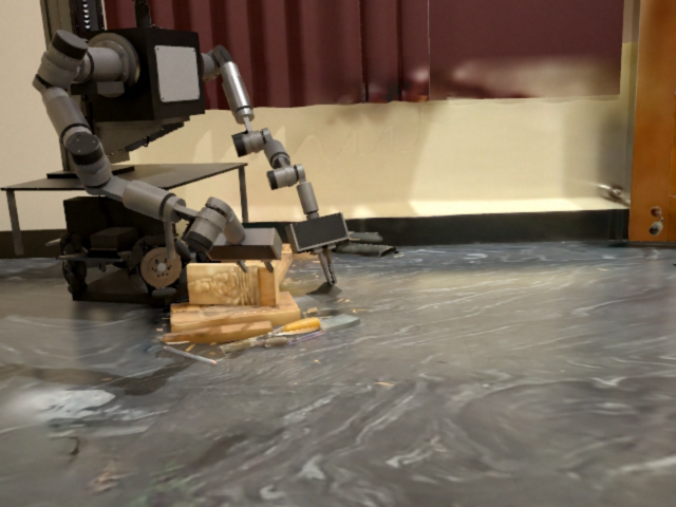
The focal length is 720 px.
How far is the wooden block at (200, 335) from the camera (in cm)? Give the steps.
Actual size ≈ 25.4 cm
Edge pixels: (161, 339), (272, 328)
Size in the image = √((272 - 161)² + (339 - 328)²) = 112 px
Distance from the camera = focal length · actual size / size in the image = 720 · 25.4 / 112 = 163.3 cm
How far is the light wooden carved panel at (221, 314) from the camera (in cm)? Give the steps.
Actual size ≈ 30.5 cm
Edge pixels: (171, 320), (297, 307)
Size in the image = √((297 - 171)² + (320 - 307)²) = 127 px
Distance from the camera = focal length · actual size / size in the image = 720 · 30.5 / 127 = 172.9 cm
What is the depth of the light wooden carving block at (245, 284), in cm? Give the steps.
Actual size ≈ 23.3 cm
Edge pixels: (188, 284), (278, 284)
Size in the image = 278 - 188 = 90 px
Distance from the camera = focal length · actual size / size in the image = 720 · 23.3 / 90 = 186.4 cm
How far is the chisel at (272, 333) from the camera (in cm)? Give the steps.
Actual size ≈ 24.3 cm
Edge pixels: (218, 347), (319, 322)
Size in the image = √((319 - 218)² + (347 - 322)²) = 104 px
Distance from the camera = focal length · actual size / size in the image = 720 · 24.3 / 104 = 168.2 cm
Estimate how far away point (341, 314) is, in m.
1.766
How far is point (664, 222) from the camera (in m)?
2.329
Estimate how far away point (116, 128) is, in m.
1.955
